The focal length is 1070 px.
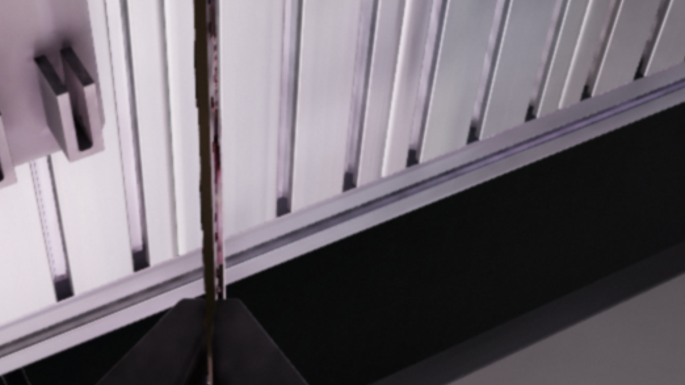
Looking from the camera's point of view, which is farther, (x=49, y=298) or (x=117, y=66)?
(x=49, y=298)

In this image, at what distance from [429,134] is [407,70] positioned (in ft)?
0.183

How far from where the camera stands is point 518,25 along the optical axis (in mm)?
556

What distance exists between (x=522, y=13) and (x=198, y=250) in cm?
20.1

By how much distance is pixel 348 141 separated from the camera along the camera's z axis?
0.564 metres

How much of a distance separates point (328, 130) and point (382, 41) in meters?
0.052

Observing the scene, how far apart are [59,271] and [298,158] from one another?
0.129 meters

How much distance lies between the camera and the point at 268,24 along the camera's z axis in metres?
0.461

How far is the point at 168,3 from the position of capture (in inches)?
16.68

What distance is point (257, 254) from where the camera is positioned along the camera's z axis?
1.862 ft

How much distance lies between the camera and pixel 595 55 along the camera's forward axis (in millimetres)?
630

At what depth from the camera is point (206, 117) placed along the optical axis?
0.134m

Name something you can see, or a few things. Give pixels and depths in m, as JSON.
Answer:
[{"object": "ram module", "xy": [204, 25], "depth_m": 0.124}]

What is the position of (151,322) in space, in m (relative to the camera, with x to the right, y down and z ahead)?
(-0.355, 0.242, 1.973)

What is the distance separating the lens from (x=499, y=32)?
0.557 metres

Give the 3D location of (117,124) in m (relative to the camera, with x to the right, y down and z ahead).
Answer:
(-0.095, -0.029, 0.451)
